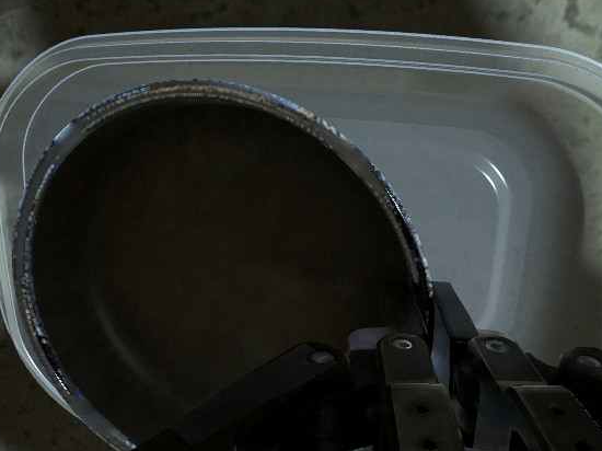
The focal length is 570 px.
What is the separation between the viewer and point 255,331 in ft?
0.654

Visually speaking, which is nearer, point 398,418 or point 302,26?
point 398,418

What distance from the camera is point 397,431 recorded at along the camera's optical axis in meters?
0.090

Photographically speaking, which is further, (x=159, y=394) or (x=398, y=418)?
(x=159, y=394)

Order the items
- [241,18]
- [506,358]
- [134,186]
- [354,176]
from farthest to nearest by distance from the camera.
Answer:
[241,18] > [134,186] > [354,176] > [506,358]

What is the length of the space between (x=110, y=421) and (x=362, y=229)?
0.359 feet

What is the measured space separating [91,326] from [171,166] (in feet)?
0.224

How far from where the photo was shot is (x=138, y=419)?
0.203 m

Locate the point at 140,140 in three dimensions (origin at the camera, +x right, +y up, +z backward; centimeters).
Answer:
(-5.2, 2.8, -18.8)

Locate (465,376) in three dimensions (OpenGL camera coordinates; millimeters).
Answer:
(37, -34, -126)

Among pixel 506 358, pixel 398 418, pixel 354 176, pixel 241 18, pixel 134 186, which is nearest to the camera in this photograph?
pixel 398 418

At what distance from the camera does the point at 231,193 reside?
0.187 m

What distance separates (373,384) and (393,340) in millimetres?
11

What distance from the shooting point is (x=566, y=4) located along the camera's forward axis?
19.0cm

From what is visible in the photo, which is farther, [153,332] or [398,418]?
[153,332]

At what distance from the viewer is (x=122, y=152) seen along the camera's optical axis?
190 millimetres

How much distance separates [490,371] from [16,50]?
235 millimetres

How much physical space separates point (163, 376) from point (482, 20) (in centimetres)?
17.2

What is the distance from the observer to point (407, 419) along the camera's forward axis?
0.093 metres

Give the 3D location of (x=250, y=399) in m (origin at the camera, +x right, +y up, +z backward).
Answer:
(-0.009, -0.032, -0.105)

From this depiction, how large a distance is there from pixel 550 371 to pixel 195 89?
0.366ft

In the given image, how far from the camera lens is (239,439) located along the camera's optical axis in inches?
3.80

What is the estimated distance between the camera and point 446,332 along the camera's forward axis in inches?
5.44
